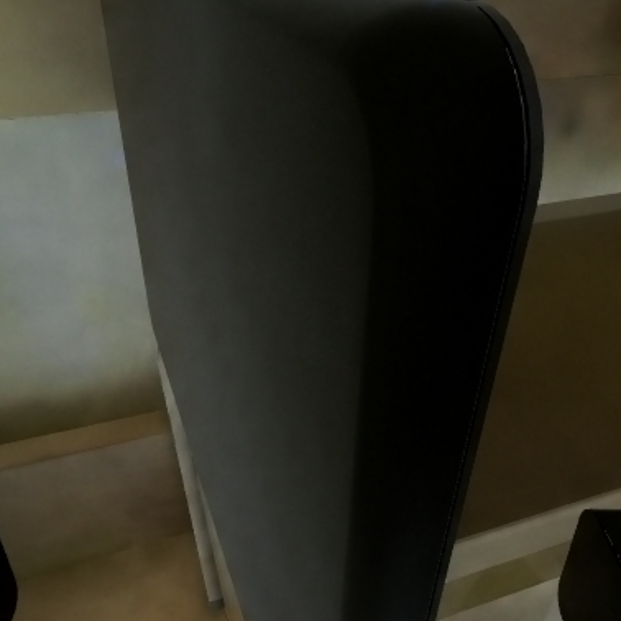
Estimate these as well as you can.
Input: Which is closest to the pincers, the spot at pixel [229, 151] or the spot at pixel [23, 114]?
Output: spot at pixel [229, 151]
